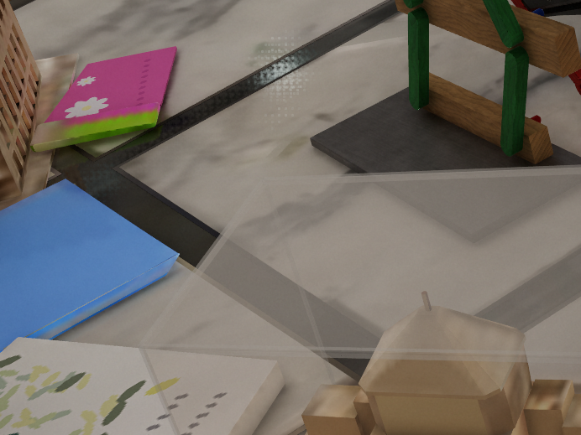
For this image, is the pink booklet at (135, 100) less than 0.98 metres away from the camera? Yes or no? No
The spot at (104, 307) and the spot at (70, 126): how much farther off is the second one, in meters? 0.32 metres
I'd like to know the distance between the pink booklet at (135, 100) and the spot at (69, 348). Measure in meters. 0.49 metres
